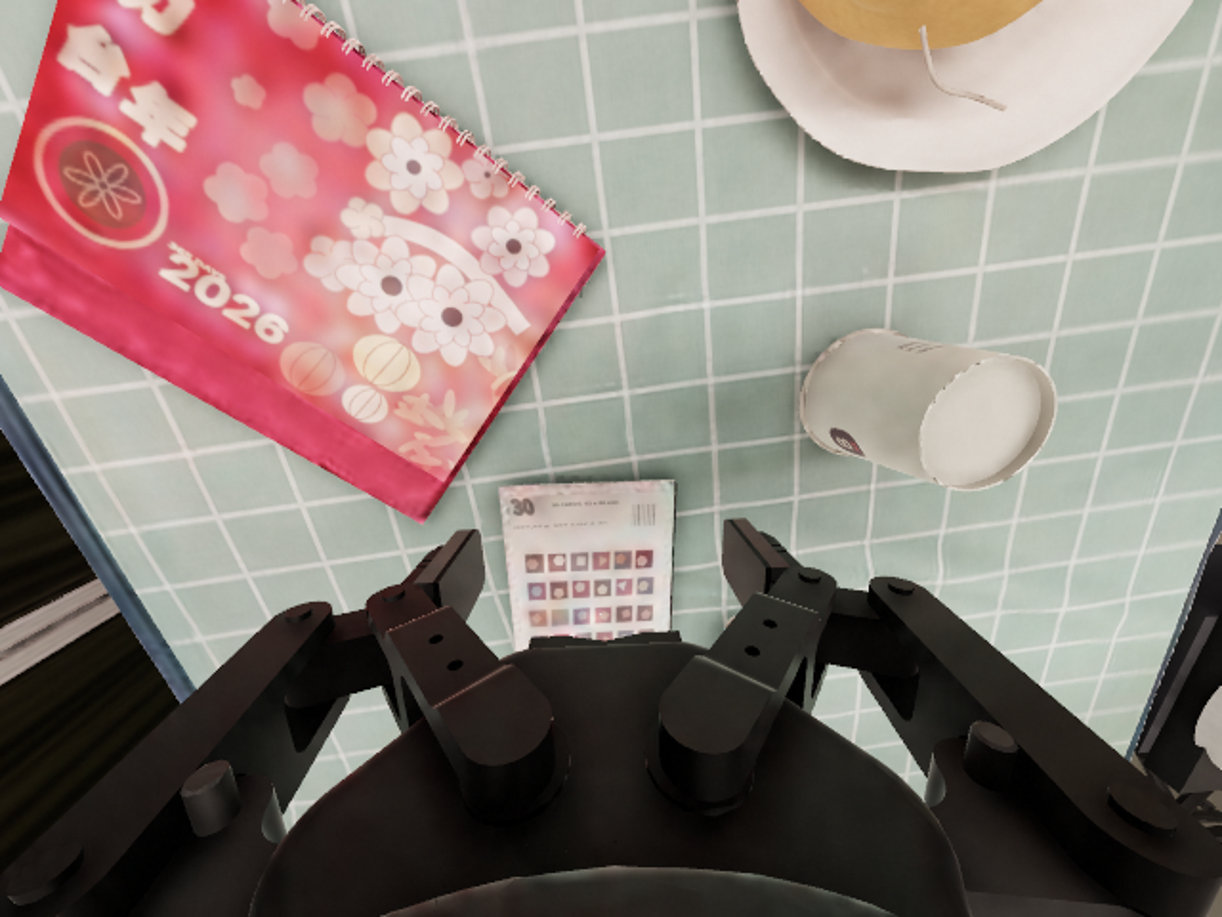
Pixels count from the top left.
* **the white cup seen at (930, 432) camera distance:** 16.3 cm
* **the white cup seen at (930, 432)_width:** 5.8 cm
